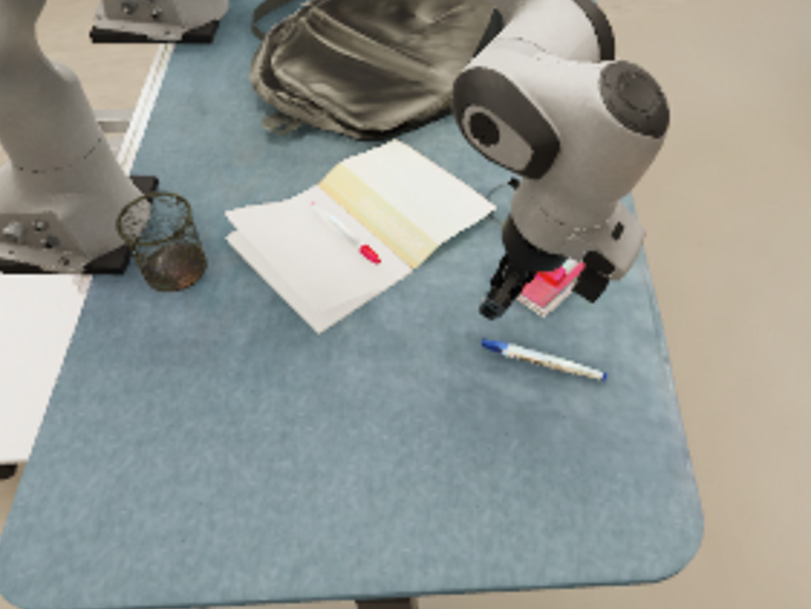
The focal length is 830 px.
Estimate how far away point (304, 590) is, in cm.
80.3
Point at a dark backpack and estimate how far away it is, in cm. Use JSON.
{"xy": [382, 41], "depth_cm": 124.7}
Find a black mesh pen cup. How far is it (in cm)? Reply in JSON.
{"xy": [174, 275], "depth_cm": 105.4}
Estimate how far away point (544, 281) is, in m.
1.023
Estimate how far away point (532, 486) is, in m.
0.864
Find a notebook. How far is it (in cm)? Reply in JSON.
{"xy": [327, 272], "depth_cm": 102.7}
